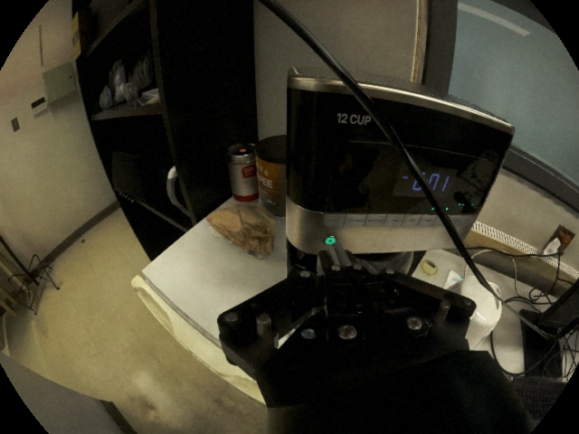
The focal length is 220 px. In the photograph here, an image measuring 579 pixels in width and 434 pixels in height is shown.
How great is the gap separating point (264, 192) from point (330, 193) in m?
0.41

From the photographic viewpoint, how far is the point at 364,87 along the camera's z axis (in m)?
0.10

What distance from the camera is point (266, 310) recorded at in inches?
3.44

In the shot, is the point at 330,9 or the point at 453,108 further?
the point at 330,9

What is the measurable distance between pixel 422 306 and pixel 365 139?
9.9 centimetres

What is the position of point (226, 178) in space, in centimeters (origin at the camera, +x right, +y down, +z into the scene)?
(-18.2, -11.1, 62.4)

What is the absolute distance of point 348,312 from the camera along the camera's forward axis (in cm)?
7.7

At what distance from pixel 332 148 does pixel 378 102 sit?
0.04 meters

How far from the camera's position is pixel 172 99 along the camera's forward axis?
374 mm

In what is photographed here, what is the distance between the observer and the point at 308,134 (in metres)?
0.12

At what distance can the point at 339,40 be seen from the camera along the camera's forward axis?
407 millimetres

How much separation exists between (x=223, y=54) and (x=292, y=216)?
0.50m

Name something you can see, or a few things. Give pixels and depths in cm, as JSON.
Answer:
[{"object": "white cabinet", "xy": [171, 313], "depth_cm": 35.8}, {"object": "brown paper bag", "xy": [256, 222], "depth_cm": 46.2}]

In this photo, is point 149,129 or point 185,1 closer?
point 185,1

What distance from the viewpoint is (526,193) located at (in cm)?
40.0

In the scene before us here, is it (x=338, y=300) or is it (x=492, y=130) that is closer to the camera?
(x=338, y=300)

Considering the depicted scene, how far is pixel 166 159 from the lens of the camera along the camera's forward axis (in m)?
1.07

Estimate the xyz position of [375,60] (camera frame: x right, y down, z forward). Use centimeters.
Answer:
(19.9, -36.1, 39.8)
